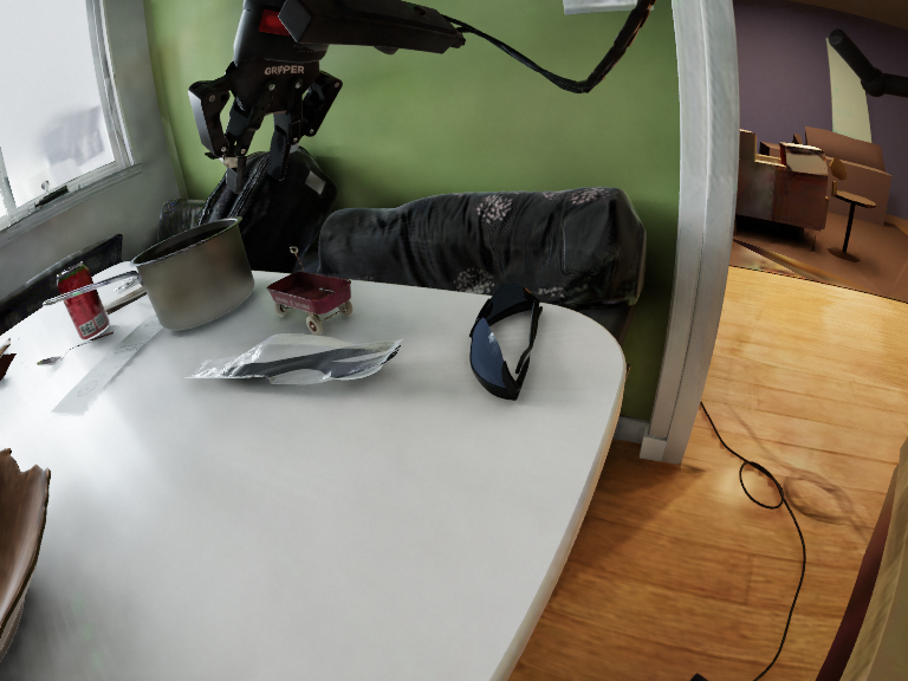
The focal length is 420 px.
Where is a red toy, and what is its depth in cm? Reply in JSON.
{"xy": [298, 286], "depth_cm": 45.3}
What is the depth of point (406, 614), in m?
0.16
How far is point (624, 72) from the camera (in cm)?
65.1
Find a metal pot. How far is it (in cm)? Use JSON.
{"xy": [181, 297], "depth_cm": 43.7}
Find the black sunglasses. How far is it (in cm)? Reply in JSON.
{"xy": [521, 298], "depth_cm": 38.1}
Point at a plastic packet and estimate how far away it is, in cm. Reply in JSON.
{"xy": [307, 352], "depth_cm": 32.1}
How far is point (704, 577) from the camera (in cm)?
71.1
